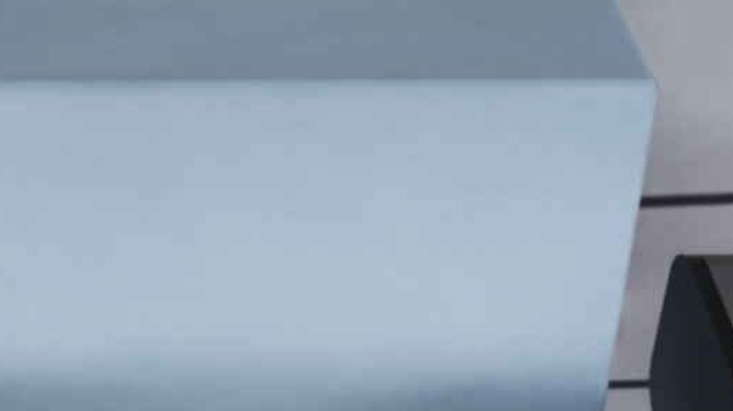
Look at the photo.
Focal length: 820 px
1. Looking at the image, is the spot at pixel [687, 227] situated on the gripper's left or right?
Right.
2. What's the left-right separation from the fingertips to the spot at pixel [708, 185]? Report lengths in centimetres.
Right 6.7 centimetres.
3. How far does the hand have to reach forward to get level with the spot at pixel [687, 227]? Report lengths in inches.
2.0 inches.
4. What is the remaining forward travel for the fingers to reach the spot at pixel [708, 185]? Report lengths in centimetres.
5.0 centimetres.
